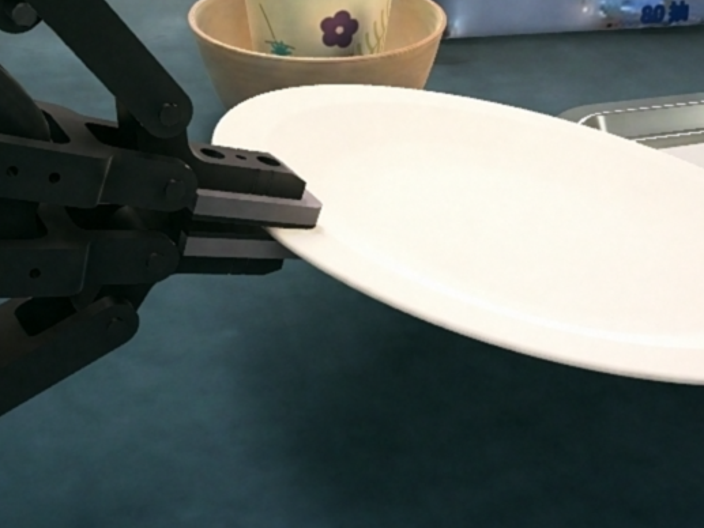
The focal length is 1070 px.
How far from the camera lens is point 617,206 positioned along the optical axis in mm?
380

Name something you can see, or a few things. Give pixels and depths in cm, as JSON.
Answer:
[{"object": "white plate", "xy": [618, 252], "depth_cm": 33.9}]

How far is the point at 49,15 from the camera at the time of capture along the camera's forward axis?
0.716 feet

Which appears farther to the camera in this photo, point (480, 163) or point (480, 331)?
point (480, 163)

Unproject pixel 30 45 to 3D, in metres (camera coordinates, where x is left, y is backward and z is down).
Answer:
(0.185, -0.624, -0.126)

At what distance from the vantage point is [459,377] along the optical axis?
0.36 m

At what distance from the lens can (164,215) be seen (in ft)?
0.88

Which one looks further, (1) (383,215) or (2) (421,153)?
(2) (421,153)

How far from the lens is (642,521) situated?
303 mm

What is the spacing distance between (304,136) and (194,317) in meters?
0.08

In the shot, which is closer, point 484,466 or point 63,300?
point 63,300

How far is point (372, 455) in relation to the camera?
326mm

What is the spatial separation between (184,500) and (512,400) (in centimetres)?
11.1

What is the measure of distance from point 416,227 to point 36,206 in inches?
4.82

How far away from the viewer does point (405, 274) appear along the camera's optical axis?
10.69 inches

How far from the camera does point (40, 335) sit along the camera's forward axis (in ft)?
0.84

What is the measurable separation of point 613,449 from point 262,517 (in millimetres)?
110

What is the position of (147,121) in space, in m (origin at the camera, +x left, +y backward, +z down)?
(0.045, -0.240, -0.032)
